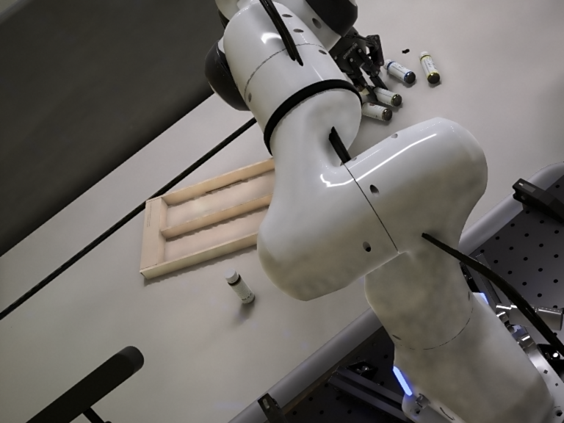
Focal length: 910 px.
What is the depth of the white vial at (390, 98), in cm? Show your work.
Actual size ≈ 5.6 cm
Edges: (374, 92), (401, 102)
Apparent size = √((401 − 374)² + (102 − 92)²) = 29 px
Distance = focal length × actual size / apparent size = 910 × 5.6 / 29 = 175.7 cm
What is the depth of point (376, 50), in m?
1.656
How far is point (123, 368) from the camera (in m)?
0.993
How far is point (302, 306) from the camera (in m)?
1.482
